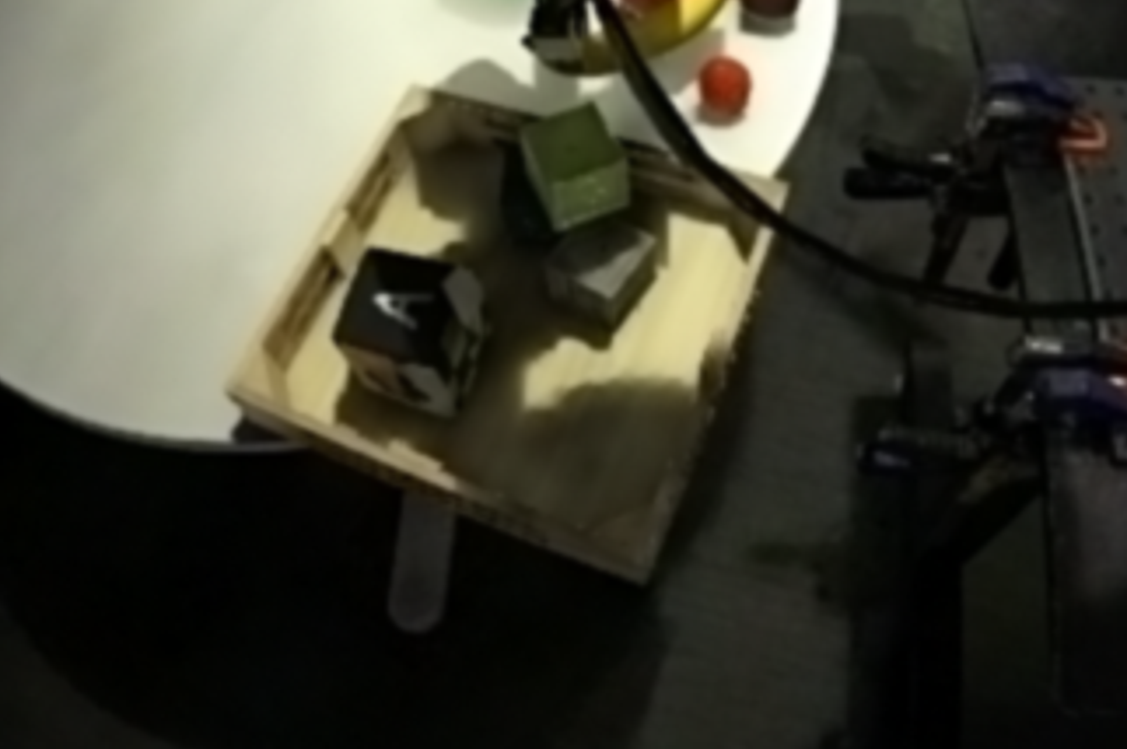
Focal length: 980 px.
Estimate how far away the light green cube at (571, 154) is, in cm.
65.3
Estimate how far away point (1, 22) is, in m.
1.000
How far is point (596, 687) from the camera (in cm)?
121.1
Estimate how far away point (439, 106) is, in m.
0.745
